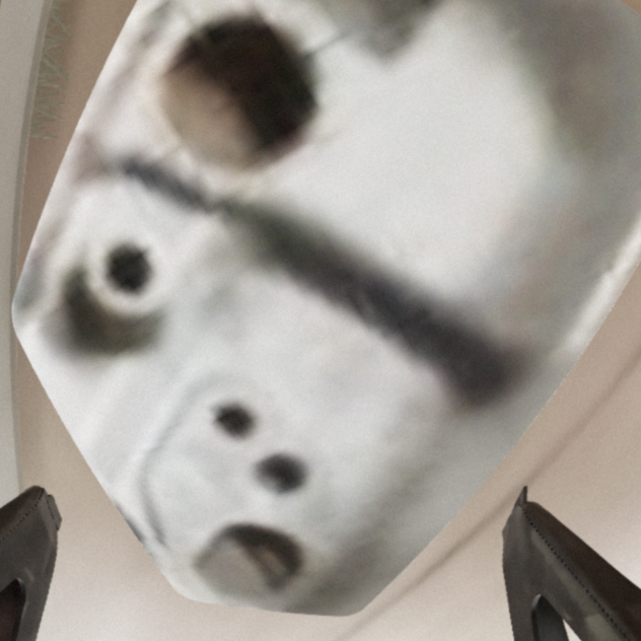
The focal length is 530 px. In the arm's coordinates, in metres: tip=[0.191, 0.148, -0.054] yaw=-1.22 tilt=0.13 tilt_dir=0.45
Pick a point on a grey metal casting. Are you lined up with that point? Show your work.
Grey metal casting: pixel (396, 172)
Where the gripper would land: (287, 441)
Offset right in the picture: about 0.014 m
Offset up in the picture: about 0.068 m
Picture right, in the arm's axes = (cos(yaw), sin(yaw)) = (cos(-1.22), sin(-1.22)) = (0.344, -0.939)
Picture up, in the arm's axes = (-sin(yaw), cos(yaw)) = (0.939, 0.344)
Move = offset right * picture right + offset up * picture up = 0.014 * (0.344, -0.939) + 0.068 * (0.939, 0.344) = (0.069, 0.010) m
Target = tip + move = (0.191, 0.148) + (0.069, 0.010) = (0.260, 0.158) m
Length of the move = sqrt(0.069^2 + 0.010^2) = 0.070 m
Lined up (within 0.02 m)? 0.070 >= 0.02, so no
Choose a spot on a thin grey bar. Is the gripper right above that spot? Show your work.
Thin grey bar: pixel (6, 172)
Where the gripper would land: (287, 441)
Offset right in the picture: about -0.059 m
Offset up in the picture: about 0.064 m
Picture right, in the arm's axes = (cos(yaw), sin(yaw)) = (cos(-1.22), sin(-1.22)) = (0.344, -0.939)
Picture up, in the arm's axes = (-sin(yaw), cos(yaw)) = (0.939, 0.344)
Move = offset right * picture right + offset up * picture up = -0.059 * (0.344, -0.939) + 0.064 * (0.939, 0.344) = (0.040, 0.077) m
Target = tip + move = (0.191, 0.148) + (0.040, 0.077) = (0.231, 0.225) m
Length of the move = sqrt(0.040^2 + 0.077^2) = 0.087 m
Lined up (within 0.02 m)? 0.087 >= 0.02, so no
